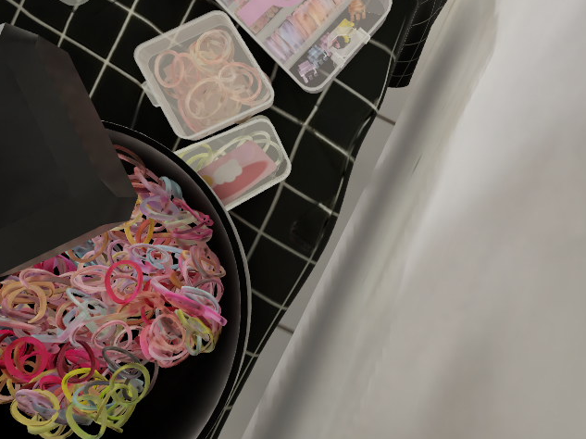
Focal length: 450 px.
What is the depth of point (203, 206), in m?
0.245
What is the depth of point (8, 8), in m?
0.288
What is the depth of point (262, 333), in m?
0.279
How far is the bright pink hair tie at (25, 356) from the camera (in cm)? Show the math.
Actual span: about 2.1 cm
Endpoints: (16, 339), (35, 376)
Apparent span = sqrt((35 - 16)^2 + (376 - 339)^2) = 42 px
Depth = focal length * actual span / apparent span = 450 * 2.1 / 42 = 22.5 cm
